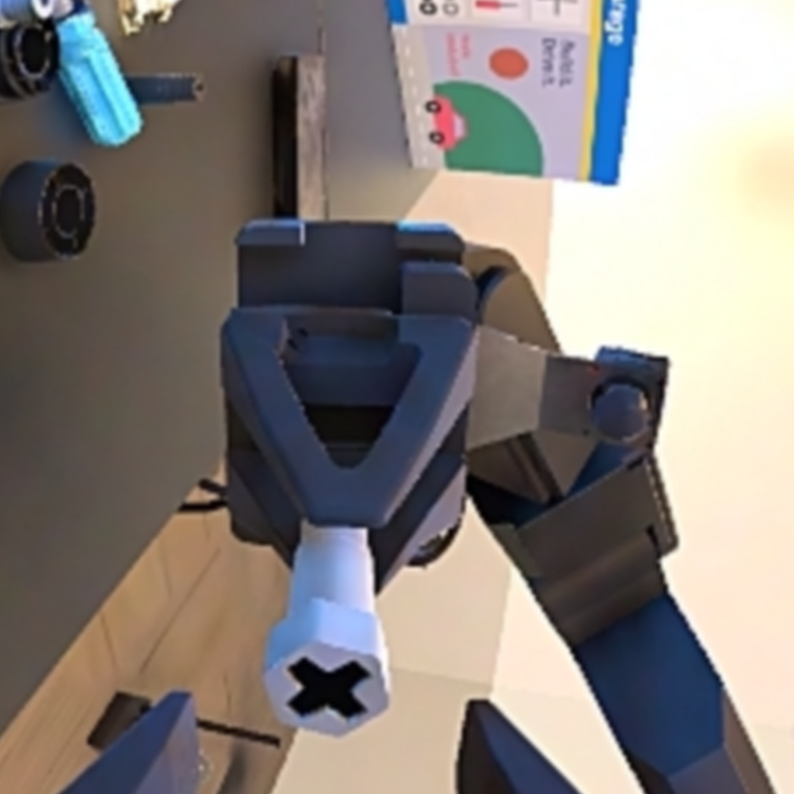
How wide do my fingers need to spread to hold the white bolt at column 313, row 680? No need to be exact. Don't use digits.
Two centimetres.

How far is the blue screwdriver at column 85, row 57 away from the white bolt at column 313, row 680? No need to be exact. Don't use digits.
Thirty-one centimetres.

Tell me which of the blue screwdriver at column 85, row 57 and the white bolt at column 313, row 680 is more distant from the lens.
The blue screwdriver.

